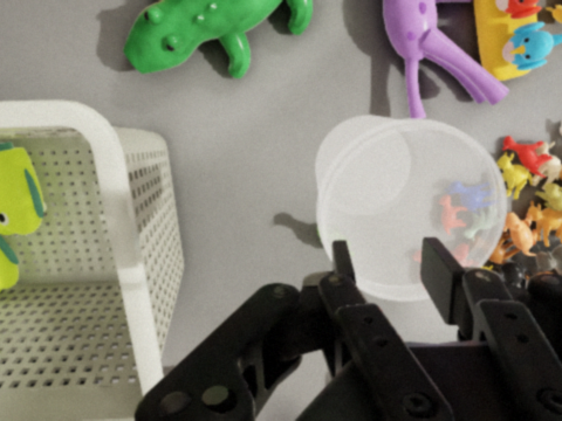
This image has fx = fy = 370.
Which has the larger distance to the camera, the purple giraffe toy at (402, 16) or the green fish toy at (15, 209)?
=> The green fish toy
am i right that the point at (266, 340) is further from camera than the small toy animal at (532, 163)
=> No
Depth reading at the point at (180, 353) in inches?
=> Roughly 14.6 inches
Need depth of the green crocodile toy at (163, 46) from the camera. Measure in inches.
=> Roughly 10.1 inches
